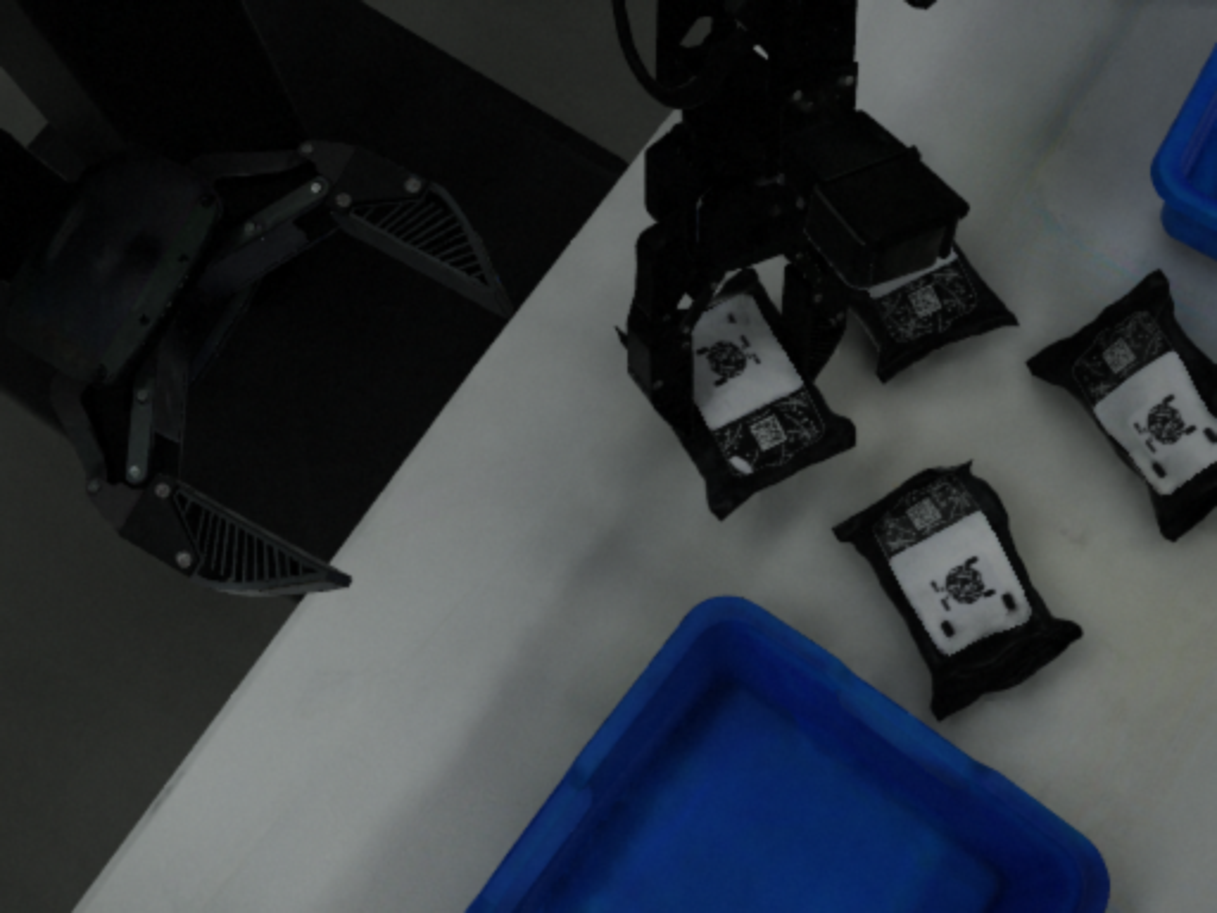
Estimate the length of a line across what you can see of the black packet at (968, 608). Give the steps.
Physical size ~ 12.1 cm
Edges: (894, 490), (1017, 686)
Size in pixels = sqrt((1017 - 894)**2 + (686 - 490)**2) = 231 px
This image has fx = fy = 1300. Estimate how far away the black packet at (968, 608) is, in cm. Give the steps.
Distance = focal length * physical size / size in pixels = 1300 * 12.1 / 231 = 68.1 cm
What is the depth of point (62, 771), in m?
1.471
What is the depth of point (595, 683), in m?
0.718
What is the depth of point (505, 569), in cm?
74.0
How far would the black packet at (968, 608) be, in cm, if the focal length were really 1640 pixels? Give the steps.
Distance = focal length * physical size / size in pixels = 1640 * 12.1 / 231 = 85.9 cm
